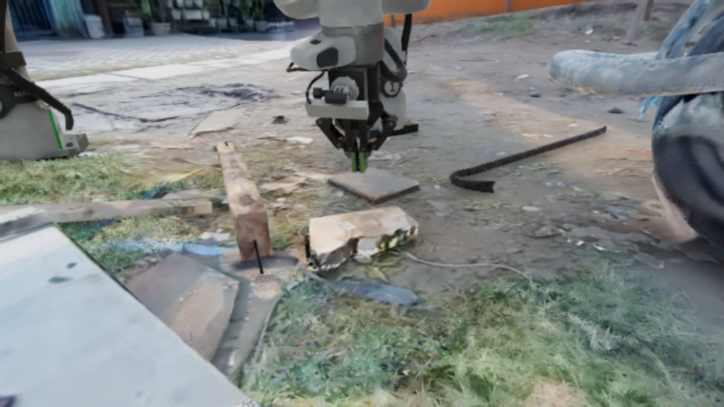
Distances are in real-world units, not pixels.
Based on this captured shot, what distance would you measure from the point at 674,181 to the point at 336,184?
1.565 ft

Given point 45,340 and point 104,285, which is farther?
point 104,285

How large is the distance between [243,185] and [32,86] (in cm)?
50.0

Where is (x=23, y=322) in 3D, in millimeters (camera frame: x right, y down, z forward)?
(-230, 81, 255)

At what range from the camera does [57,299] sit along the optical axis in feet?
0.91

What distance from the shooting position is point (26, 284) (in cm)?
29.2

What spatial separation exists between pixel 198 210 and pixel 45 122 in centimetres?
43.1

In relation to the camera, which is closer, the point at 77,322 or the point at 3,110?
the point at 77,322

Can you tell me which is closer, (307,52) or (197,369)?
(197,369)

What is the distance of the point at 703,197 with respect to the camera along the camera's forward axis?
0.40 meters

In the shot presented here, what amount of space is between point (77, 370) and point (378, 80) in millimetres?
471

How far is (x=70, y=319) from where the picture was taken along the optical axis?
0.26 meters

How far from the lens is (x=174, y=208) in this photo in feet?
1.76

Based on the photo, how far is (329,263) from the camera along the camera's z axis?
41.9 cm

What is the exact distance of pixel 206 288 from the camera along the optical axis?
376 mm

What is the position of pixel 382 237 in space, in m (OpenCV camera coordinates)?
(0.025, 0.041, 0.450)

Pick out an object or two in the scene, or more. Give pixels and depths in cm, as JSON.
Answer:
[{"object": "long wooden plank", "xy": [201, 204], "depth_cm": 55.7}, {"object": "brown wooden beam", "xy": [239, 191], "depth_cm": 49.1}, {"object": "dark ribbed bar", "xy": [459, 174], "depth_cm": 68.9}, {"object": "pale chunk", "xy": [352, 237], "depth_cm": 44.2}]

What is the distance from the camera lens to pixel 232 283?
390 millimetres
